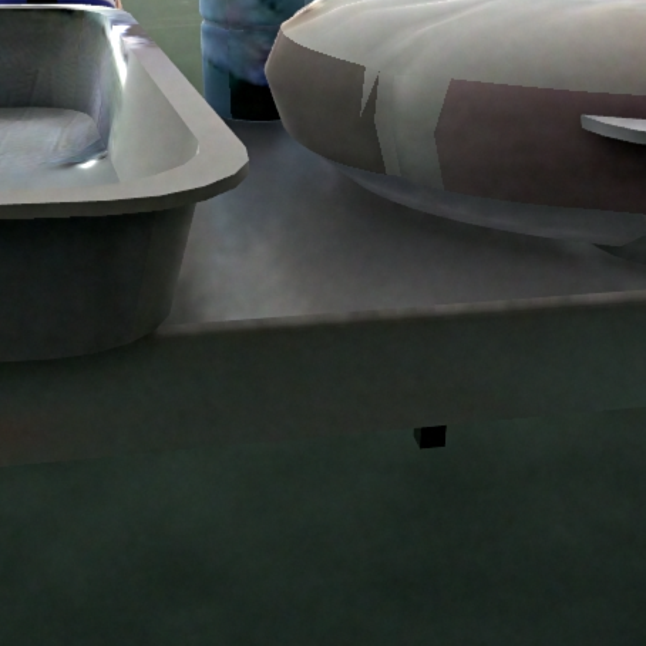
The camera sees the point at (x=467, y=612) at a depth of 1.2 m.
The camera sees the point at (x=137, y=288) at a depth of 0.2 m.
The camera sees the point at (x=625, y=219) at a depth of 0.3 m.
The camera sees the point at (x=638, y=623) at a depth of 1.2 m.
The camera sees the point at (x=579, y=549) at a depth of 1.3 m.
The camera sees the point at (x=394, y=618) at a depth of 1.2 m.
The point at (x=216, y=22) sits 0.4 m from the camera.
